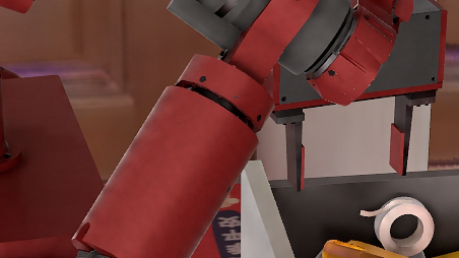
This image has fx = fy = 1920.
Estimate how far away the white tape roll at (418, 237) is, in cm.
188.6
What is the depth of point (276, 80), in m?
1.627
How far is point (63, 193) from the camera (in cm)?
149.8
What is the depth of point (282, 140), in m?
3.670
